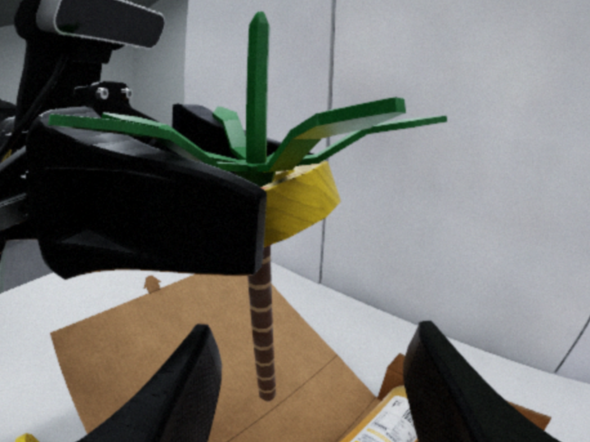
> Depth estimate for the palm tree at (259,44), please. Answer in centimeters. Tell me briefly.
The distance from the camera to the palm tree at (259,44) is 8.0 centimeters.
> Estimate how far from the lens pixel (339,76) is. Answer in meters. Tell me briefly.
The distance between the lens and pixel (339,76) is 0.361 meters.
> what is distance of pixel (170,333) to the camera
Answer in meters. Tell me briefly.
In this image, the depth of pixel (170,333) is roughly 0.251 meters.
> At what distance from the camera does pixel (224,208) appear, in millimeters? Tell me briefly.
In this image, the depth of pixel (224,208) is roughly 65 millimeters.
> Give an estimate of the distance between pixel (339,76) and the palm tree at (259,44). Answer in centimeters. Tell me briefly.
The real-world distance between pixel (339,76) and the palm tree at (259,44) is approximately 32.0 centimeters.
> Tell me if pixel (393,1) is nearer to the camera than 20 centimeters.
No
